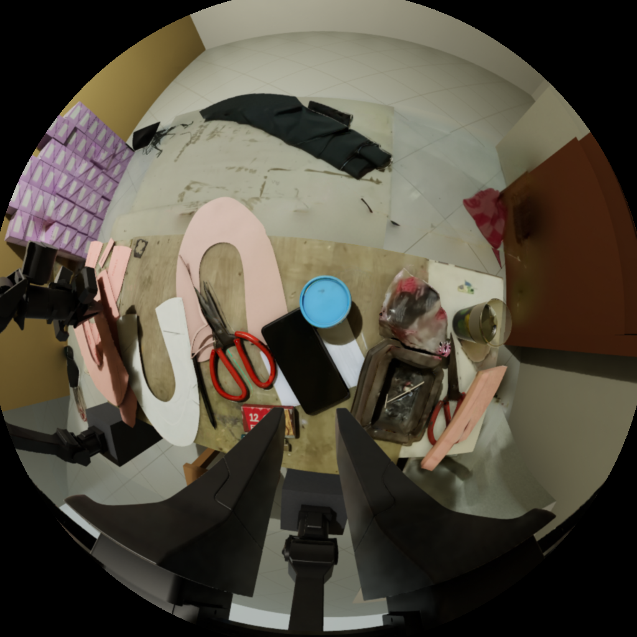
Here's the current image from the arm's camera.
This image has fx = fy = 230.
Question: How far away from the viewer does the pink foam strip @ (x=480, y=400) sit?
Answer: Approximately 31.7 cm.

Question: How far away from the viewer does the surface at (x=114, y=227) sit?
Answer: Approximately 103.0 cm.

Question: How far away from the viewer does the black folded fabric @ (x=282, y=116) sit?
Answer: Approximately 92.8 cm.

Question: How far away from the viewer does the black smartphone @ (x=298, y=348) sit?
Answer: Approximately 34.8 cm.

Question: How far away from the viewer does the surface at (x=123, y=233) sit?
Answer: Approximately 102.2 cm.

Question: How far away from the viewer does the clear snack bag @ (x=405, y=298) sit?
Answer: Approximately 31.0 cm.

